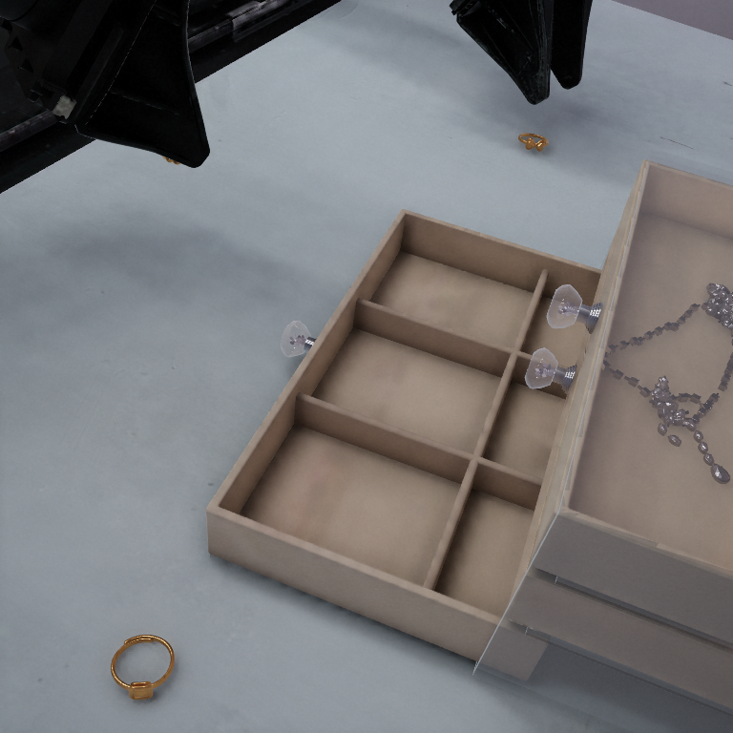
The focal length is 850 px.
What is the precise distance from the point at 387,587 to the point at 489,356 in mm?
149

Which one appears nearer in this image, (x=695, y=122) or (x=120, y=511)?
(x=120, y=511)

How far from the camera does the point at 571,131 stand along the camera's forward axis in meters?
0.63

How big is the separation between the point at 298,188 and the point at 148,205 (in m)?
0.09

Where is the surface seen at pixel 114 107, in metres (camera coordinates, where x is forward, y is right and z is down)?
(0.391, -0.116, -0.119)

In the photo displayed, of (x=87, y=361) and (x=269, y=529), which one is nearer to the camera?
(x=269, y=529)

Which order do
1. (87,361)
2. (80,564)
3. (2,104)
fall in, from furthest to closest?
(2,104)
(87,361)
(80,564)

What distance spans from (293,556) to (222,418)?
9.5cm

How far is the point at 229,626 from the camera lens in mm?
316

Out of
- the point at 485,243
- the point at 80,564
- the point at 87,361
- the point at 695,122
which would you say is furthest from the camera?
the point at 695,122

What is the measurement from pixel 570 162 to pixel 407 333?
9.68 inches

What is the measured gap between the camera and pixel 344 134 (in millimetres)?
582

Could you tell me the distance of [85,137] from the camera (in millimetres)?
568

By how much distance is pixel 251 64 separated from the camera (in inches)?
25.02

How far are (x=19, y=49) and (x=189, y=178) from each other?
15.3 cm

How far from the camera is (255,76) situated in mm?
623

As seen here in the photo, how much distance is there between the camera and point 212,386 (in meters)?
0.40

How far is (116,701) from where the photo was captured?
0.29 metres

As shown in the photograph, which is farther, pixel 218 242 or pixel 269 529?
pixel 218 242

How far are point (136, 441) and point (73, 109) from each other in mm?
145

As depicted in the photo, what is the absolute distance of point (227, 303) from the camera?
44.3 cm

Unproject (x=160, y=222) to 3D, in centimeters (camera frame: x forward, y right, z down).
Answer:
(48.3, -11.7, -8.2)

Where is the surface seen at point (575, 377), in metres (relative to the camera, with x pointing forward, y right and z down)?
(0.352, 0.087, 0.005)
